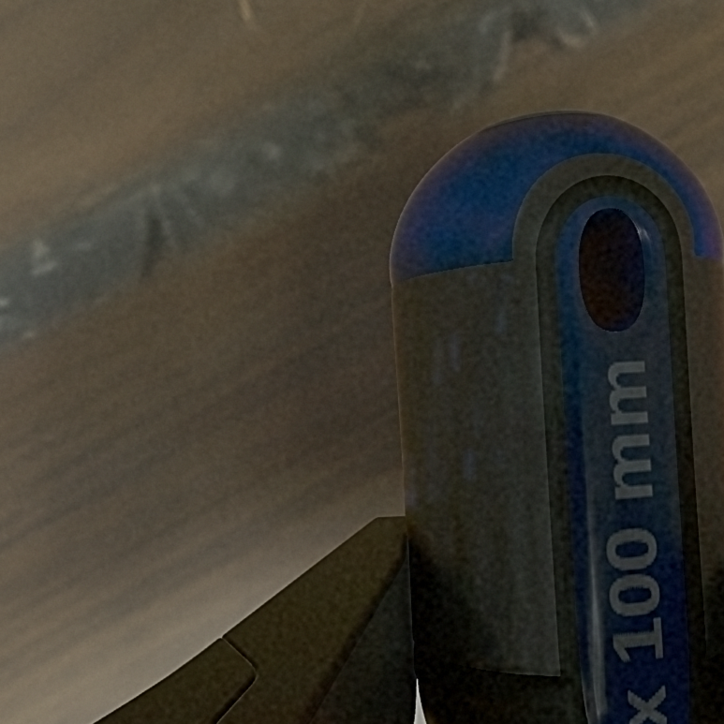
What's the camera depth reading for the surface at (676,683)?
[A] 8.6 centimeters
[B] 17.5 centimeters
[A]
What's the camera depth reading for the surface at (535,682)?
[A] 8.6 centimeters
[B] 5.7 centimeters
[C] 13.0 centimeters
[A]
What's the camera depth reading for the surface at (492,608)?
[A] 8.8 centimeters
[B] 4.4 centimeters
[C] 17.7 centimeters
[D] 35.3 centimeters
[A]
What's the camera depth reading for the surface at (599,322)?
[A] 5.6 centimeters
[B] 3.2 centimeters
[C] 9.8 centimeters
[C]
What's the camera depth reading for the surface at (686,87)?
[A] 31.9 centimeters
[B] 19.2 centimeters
[B]
